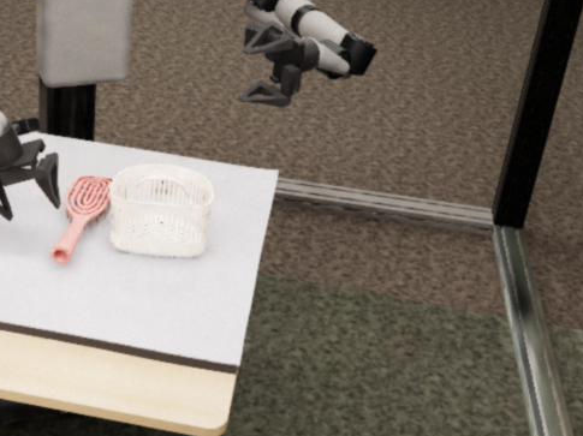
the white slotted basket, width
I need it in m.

0.15

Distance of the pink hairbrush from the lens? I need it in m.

1.61

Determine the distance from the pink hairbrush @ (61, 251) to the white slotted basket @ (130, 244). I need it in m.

0.11

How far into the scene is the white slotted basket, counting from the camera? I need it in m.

1.63

